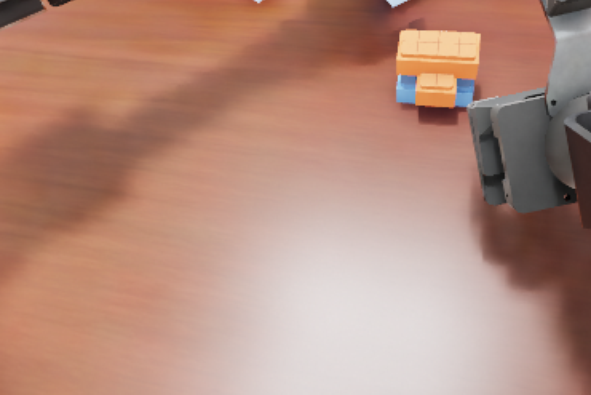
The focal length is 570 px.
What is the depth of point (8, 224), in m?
0.51
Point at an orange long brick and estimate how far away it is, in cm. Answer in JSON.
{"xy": [464, 51], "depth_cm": 44.9}
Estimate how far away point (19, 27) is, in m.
0.66
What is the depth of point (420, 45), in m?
0.46
